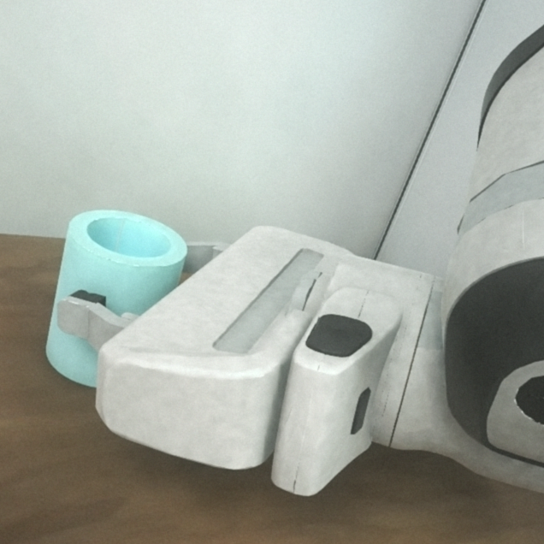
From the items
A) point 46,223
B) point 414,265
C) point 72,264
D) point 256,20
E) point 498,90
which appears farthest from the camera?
point 414,265

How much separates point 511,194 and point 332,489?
195 mm

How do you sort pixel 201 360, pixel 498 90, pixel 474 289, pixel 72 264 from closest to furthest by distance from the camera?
pixel 474 289 → pixel 201 360 → pixel 498 90 → pixel 72 264

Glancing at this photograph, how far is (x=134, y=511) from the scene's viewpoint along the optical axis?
11.51 inches

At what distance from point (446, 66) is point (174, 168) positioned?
0.870 feet

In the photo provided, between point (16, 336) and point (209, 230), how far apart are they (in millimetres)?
254

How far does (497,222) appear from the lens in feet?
0.712

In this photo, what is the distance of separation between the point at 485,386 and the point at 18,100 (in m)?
0.420

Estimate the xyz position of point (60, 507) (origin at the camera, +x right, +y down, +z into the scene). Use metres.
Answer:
(-0.092, 0.103, 0.282)

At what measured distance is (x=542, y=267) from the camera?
0.636 ft

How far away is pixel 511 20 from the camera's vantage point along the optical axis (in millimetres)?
538

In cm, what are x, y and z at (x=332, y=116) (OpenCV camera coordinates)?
(5.5, -14.0, 57.9)

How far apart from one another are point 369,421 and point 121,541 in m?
0.119

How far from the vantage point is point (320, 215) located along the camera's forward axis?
0.629 metres

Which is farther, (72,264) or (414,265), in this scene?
(414,265)

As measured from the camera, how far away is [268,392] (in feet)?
0.824

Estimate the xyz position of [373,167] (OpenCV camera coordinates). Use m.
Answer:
(0.098, -0.101, 0.619)

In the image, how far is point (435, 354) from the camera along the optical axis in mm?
275

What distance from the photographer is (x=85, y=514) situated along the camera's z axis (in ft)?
0.929

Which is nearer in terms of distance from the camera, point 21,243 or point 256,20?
point 21,243

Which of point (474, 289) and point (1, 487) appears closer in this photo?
point (474, 289)

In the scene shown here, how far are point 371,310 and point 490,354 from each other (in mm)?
78

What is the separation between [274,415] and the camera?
0.262 m
